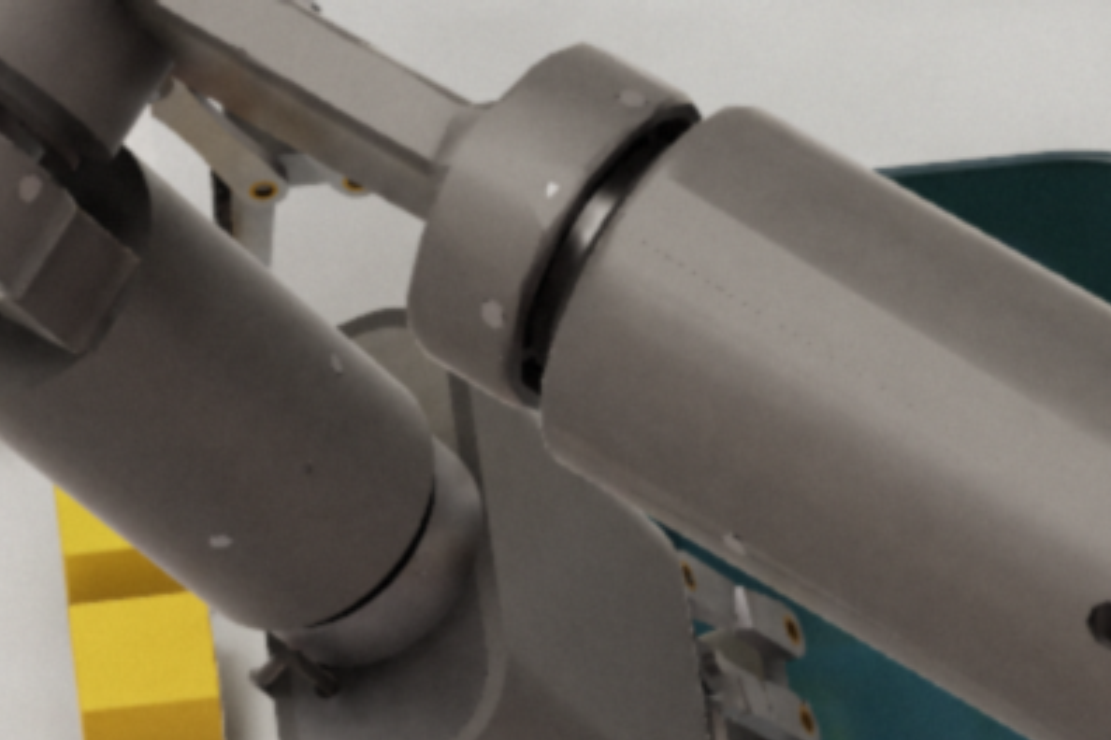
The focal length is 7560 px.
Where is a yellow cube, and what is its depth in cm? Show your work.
Pixel: (152, 676)
Endpoints: (75, 697), (218, 682)
Apparent size = √((218 - 75)² + (697 - 682)²) = 144 px
Actual size ≈ 3.0 cm
Depth = focal length × actual size / apparent size = 7560 × 3.0 / 144 = 157.5 cm
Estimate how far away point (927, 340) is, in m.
1.066
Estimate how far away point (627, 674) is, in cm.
127.7
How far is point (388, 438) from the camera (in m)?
1.213
